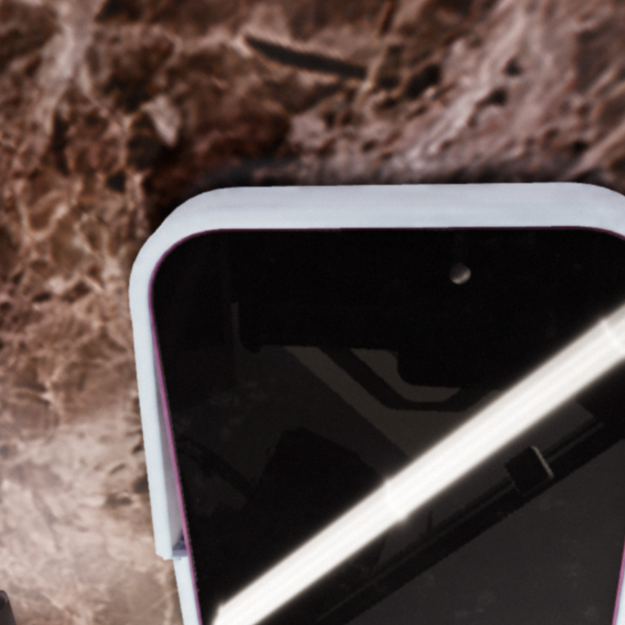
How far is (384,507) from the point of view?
126 mm

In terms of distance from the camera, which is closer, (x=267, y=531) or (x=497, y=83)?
(x=497, y=83)

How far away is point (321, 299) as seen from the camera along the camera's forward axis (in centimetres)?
11.1

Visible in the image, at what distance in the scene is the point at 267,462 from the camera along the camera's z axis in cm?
12.5

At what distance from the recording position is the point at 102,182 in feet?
0.393

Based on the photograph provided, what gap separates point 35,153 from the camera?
0.390ft

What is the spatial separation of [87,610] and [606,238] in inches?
4.75

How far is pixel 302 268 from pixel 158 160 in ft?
0.089

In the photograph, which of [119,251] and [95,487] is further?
[95,487]

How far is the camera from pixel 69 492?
0.147 meters

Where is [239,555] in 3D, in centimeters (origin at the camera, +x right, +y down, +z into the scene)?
(-1.2, 4.0, 13.4)

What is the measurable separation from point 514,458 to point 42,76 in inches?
3.42

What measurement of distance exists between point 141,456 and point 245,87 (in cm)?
6.7

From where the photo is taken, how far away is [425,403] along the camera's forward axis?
11.7 cm

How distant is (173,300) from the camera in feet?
0.374

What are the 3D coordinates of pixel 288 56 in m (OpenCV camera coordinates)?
(-0.003, -0.034, 0.109)
